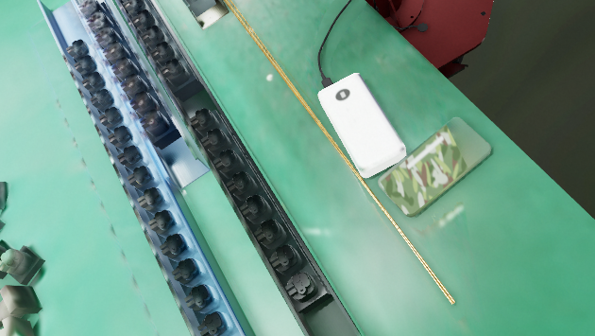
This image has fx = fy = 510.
What is the distance between the camera and the long blue rail located at [113, 125]?
Answer:
32.1 in
camera to the short blue grey rail located at [100, 8] distance pls
Answer:
36.6 in
At what distance from the camera does the white power bank located at [345, 97] appear?
Answer:
29.7 in
What is the direct line distance between the spot at pixel [437, 155] and the long blue rail located at [113, 125]?
Answer:
19.8 in
Which one is more distant from the lens: the spot at pixel [164, 108] or the spot at pixel [454, 168]?
Answer:
The spot at pixel [164, 108]
How far off is the phone located at [420, 178] from whoever took this picture?
Answer:
27.4 in
